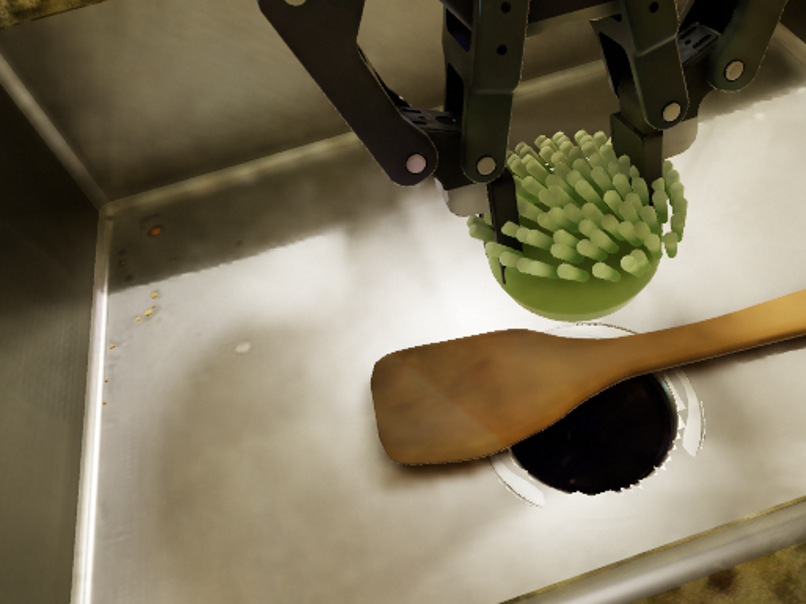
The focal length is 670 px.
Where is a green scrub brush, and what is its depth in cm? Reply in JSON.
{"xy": [615, 228], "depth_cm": 18.7}
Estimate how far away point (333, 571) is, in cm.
31.2
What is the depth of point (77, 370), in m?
0.381
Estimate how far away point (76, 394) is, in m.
0.371
